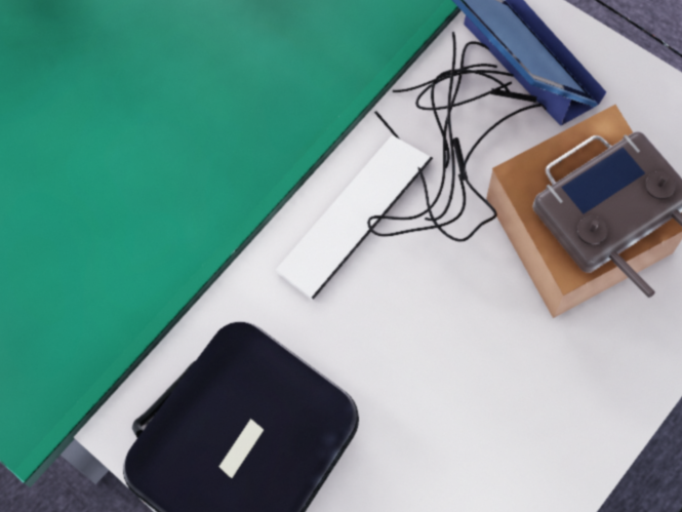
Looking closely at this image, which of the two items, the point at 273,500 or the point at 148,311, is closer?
the point at 273,500

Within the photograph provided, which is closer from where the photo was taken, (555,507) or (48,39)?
(555,507)

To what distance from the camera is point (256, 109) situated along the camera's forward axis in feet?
6.244

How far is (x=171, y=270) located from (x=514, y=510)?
589 millimetres

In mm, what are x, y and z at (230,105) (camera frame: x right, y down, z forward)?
(-170, -231, 1907)

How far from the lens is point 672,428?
246.7cm

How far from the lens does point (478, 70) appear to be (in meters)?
1.918

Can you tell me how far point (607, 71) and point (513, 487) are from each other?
0.659m

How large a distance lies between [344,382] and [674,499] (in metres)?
0.952

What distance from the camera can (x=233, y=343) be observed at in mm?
1695

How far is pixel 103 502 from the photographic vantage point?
2.441 m

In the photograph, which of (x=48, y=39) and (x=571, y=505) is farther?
(x=48, y=39)

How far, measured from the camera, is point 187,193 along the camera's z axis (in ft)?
6.095

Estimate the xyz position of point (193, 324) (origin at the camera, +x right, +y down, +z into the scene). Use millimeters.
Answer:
(-214, 99, 1802)

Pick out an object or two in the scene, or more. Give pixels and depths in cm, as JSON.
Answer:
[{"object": "black case", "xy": [253, 404], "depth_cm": 166.3}, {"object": "flat white box", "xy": [372, 182], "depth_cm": 185.8}, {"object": "remote control", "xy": [650, 195], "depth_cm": 168.9}, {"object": "tablet", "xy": [499, 29], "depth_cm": 183.3}]

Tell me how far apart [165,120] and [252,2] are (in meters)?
0.243

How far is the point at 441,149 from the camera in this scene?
1888 mm

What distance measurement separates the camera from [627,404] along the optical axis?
1.747 metres
